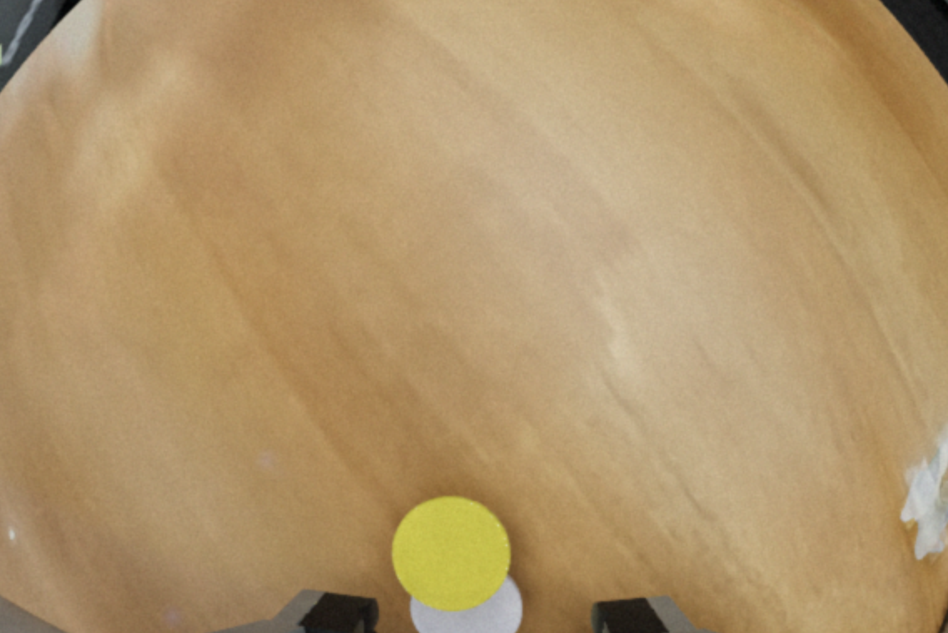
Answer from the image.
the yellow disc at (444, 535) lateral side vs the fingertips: left
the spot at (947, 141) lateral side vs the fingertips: right
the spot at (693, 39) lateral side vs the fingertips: right
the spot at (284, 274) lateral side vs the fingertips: left
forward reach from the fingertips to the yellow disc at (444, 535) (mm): 27
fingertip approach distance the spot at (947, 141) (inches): 1.3
